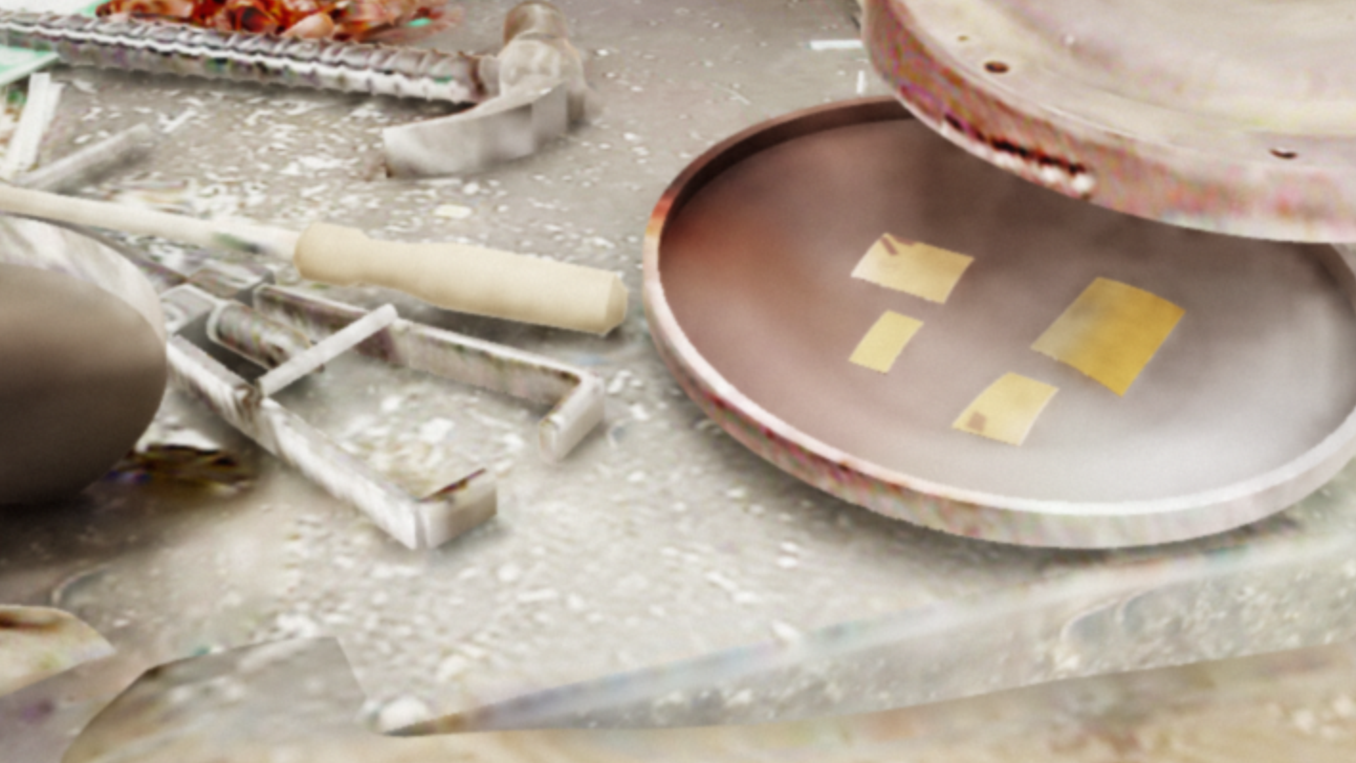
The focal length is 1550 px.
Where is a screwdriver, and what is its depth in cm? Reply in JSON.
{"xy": [593, 308], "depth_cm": 41.2}
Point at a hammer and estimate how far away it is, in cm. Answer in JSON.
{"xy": [544, 79], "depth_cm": 50.9}
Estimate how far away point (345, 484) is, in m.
0.354
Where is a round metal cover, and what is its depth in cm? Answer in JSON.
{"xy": [1211, 125], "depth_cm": 37.0}
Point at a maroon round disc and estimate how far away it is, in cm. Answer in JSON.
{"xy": [787, 239], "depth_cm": 45.1}
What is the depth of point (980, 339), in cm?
42.5
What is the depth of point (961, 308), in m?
0.437
